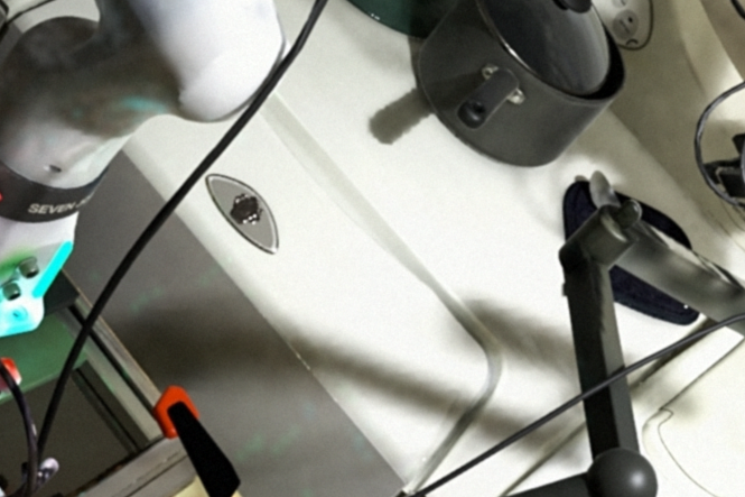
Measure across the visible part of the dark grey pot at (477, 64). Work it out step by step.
Actual span: about 18.2 cm
Edge pixels: (449, 11), (588, 126)
Apparent span = sqrt((588 - 449)^2 + (126 - 11)^2) = 180 px
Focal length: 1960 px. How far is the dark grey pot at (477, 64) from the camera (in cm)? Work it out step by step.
Distance = focal length * actual span / apparent span = 1960 * 18.2 / 180 = 198.2 cm
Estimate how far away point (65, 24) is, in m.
1.49
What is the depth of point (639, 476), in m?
1.24
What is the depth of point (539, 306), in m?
1.87
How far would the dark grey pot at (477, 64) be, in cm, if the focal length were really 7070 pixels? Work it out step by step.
Distance = focal length * actual span / apparent span = 7070 * 18.2 / 180 = 714.9 cm
